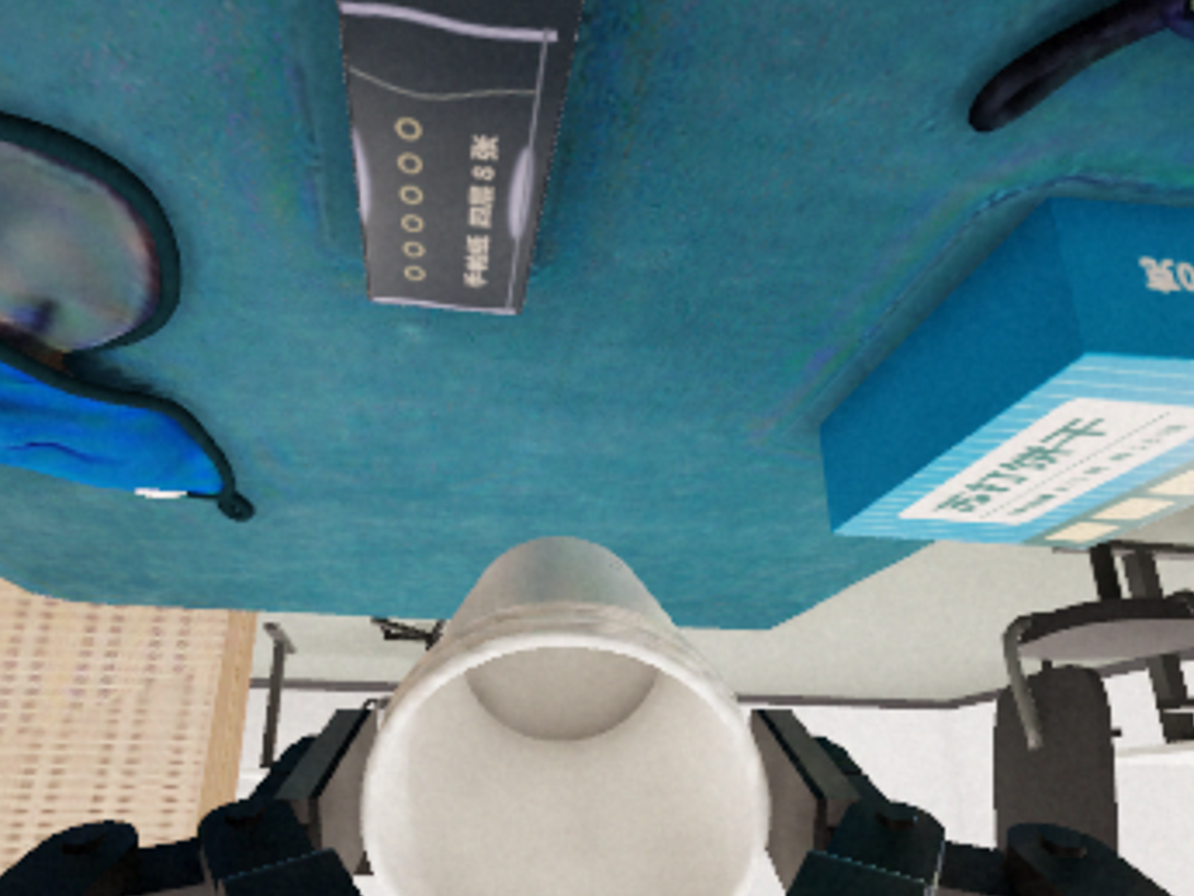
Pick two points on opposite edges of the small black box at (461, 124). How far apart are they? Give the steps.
Actual size ~ 5.1 cm
Edge pixels: (350, 124), (559, 124)
Apparent size = 559 - 350 = 209 px
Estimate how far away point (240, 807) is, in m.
0.105
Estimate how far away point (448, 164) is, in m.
0.206
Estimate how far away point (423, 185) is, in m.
0.213
